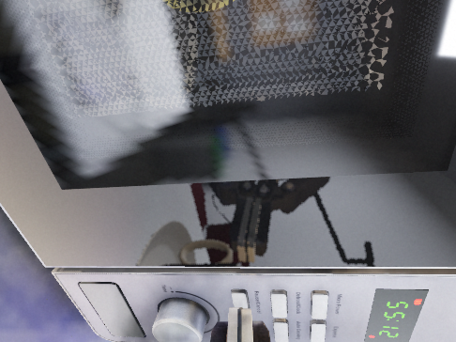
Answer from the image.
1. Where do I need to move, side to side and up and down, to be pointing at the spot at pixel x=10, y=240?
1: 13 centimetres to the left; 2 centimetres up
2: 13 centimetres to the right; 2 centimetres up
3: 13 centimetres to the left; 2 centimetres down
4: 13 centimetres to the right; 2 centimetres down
1
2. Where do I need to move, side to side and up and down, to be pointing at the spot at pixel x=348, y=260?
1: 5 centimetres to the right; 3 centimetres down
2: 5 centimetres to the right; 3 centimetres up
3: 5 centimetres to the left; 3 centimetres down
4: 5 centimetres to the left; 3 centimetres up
2
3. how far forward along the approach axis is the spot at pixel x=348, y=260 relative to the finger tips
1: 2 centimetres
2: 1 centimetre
2
